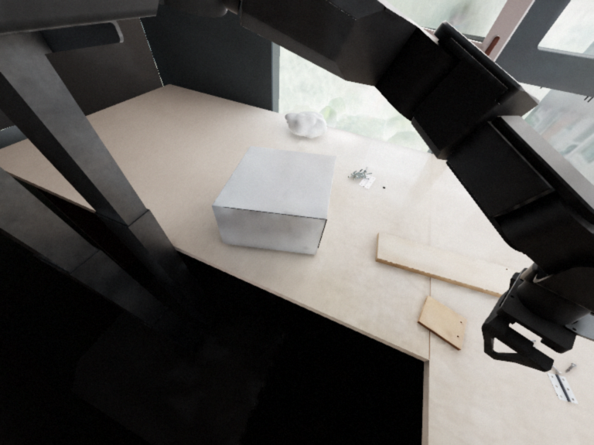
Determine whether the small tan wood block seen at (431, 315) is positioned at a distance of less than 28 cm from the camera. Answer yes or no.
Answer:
no
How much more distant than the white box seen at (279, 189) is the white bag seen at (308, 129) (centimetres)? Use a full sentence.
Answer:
The additional distance from the camera to the white bag seen at (308, 129), beyond the white box seen at (279, 189), is 36.7 cm.
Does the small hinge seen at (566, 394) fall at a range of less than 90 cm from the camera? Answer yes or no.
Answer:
yes
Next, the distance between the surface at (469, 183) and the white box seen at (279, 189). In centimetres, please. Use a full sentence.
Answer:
Between the surface at (469, 183) and the white box seen at (279, 189), the distance is 31.3 cm.
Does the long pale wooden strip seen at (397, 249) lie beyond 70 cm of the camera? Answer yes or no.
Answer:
no
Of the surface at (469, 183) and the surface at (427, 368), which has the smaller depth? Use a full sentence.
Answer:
Weighing the surface at (469, 183) against the surface at (427, 368) for camera distance, the nearer is the surface at (469, 183).
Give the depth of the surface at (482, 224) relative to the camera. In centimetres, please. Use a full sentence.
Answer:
In this image, the depth of the surface at (482, 224) is roughly 62.1 cm.
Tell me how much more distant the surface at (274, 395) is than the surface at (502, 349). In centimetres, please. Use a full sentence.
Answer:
The depth of the surface at (274, 395) exceeds that of the surface at (502, 349) by 50.3 cm.
